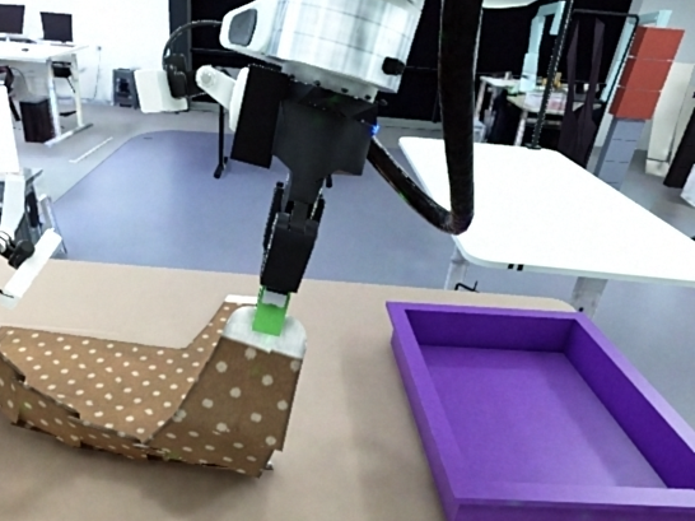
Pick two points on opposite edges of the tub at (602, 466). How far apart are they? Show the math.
True size ≈ 29.9 cm
Opposite edges: (413, 416), (690, 426)
Size in the image = √((690 − 413)² + (426 − 416)²) = 277 px
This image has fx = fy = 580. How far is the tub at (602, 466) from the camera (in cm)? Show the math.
Depth = focal length × true size ÷ size in the image = 580 × 29.9 ÷ 277 = 62.6 cm
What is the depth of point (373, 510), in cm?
58.5
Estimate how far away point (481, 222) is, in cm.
138.3
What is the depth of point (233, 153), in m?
0.372
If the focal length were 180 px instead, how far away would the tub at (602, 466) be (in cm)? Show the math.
Depth = focal length × true size ÷ size in the image = 180 × 29.9 ÷ 277 = 19.4 cm
